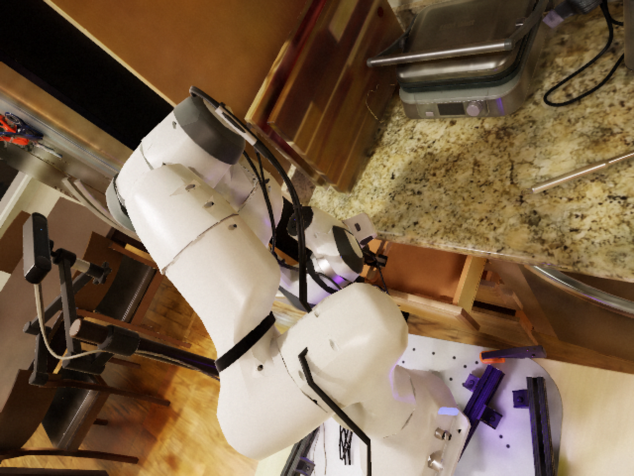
### How big is the depth gap between the chair near column 62, row 422 and the metal utensil near column 568, row 177? (in millimeters) Digits only.
1361

### How big is the depth gap between the point at column 400, row 47 and the point at column 468, row 394? (in millimeters) Digits only.
335

### How big is the depth gap between the point at column 267, row 70 and the point at column 583, row 382? (in millimeters) Digits only.
399

